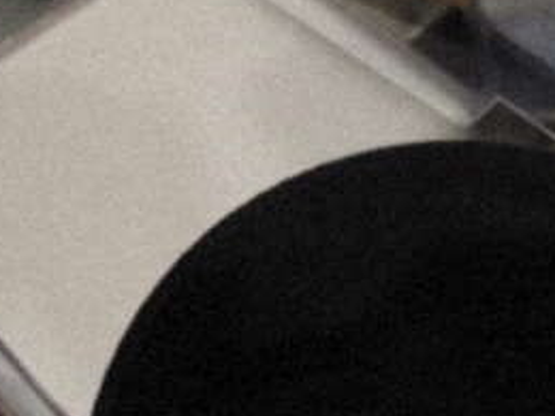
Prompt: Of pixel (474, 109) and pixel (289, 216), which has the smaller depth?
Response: pixel (289, 216)

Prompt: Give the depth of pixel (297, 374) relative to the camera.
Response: 127 millimetres

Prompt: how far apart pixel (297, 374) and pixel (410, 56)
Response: 282 millimetres

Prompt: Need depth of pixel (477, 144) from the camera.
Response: 100 millimetres

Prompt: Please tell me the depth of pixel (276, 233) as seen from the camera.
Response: 103 millimetres

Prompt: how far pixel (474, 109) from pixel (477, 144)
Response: 297 millimetres

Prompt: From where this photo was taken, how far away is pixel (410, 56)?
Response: 387 millimetres

